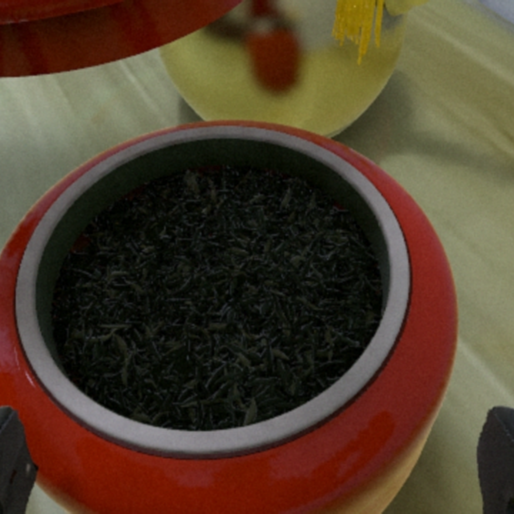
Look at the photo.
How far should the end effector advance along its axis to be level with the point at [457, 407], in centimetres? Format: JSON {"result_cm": 7.5}
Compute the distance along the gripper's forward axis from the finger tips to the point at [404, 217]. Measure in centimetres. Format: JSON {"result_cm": 5.8}
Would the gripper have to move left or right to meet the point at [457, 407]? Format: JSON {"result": "right"}
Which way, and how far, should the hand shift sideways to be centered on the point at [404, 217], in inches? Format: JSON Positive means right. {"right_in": 1.6}
